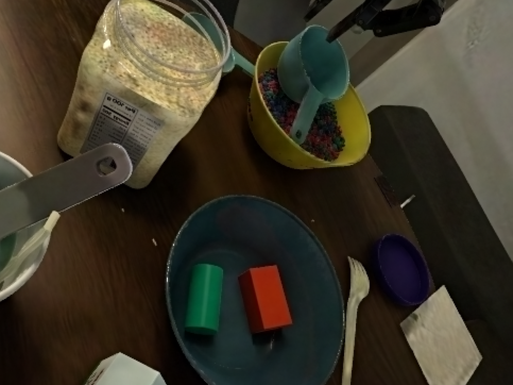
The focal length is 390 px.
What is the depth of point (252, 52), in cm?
56.1
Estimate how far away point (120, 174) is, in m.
0.20
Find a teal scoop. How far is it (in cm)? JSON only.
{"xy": [302, 78], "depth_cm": 44.5}
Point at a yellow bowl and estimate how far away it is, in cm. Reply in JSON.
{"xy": [268, 136], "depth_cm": 44.8}
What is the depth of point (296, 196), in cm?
48.6
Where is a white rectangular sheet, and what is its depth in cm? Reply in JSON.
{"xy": [440, 334], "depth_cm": 50.6}
